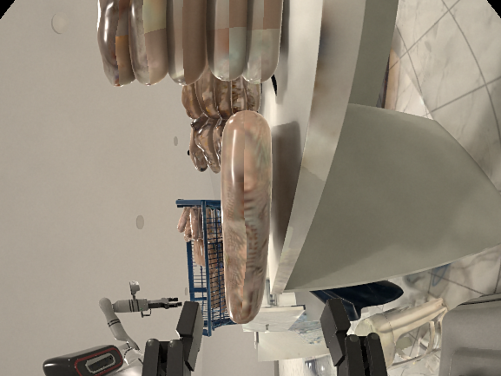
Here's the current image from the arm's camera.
hand-frame displacement to the spot at (192, 144) (meters): 0.136 left; 0.021 up; 0.396 forward
gripper tip distance to the spot at (206, 24) (meters): 0.182
lateral correction for the spot at (280, 28) (meters): 0.013 right
Up/down to aim the fingers at the spot at (280, 28) (camera frame): up
forward gap from the gripper tips along the tool axis to the spot at (280, 28) (meters): 0.086
